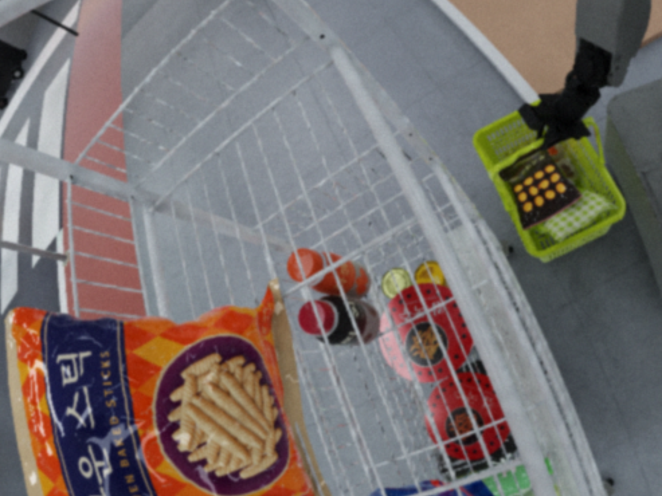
What's the distance to the snack rack at column 469, row 304 from the camera position? Use a full sentence. The distance from the camera to the snack rack at column 469, row 304 is 237 millimeters.
For the green basket at column 603, row 223 and the orange snack bag at column 108, row 467, how much farther from the camera is the first? Use a full sentence. Along the optical axis, the green basket at column 603, row 223 lies beyond the orange snack bag at column 108, row 467 by 567 millimeters.
From the camera's point of view, how much farther is the point at column 536, row 58 than the point at column 442, row 386? Use a full sentence. Along the optical axis, the point at column 536, row 58 lies beyond the point at column 442, row 386 by 545 millimeters.
Please verify whether the lens is less than 800 millimeters from the point at column 202, row 157. Yes or no? no
